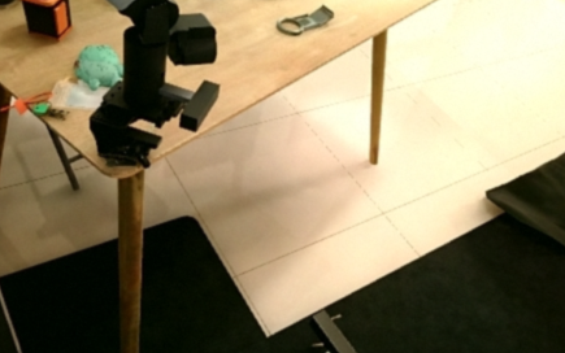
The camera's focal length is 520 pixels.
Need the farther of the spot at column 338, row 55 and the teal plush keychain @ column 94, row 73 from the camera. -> Seen from the camera, of the spot at column 338, row 55 and the teal plush keychain @ column 94, row 73 the further one is the spot at column 338, row 55.
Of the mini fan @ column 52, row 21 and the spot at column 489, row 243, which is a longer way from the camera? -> Of the mini fan @ column 52, row 21 and the spot at column 489, row 243, the camera is farther from the spot at column 489, row 243.
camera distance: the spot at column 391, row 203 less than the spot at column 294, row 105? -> yes
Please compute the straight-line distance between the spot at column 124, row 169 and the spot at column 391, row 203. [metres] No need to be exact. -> The spot at column 124, row 169 and the spot at column 391, row 203 are 1.3 metres apart.
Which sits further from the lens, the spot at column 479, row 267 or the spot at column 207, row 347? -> Comparing the spot at column 479, row 267 and the spot at column 207, row 347, the more distant object is the spot at column 479, row 267.
